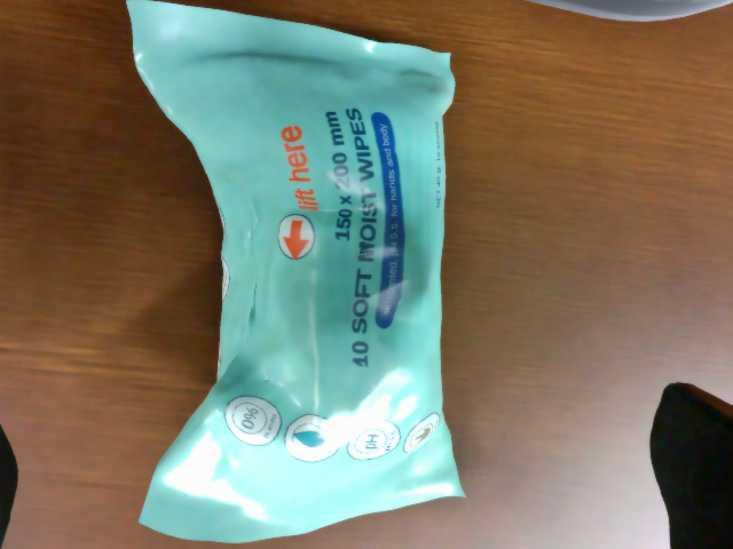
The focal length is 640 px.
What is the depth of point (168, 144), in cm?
17.9
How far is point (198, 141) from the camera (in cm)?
13.3
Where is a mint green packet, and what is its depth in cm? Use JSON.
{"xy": [347, 172], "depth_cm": 13.6}
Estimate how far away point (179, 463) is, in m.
0.142
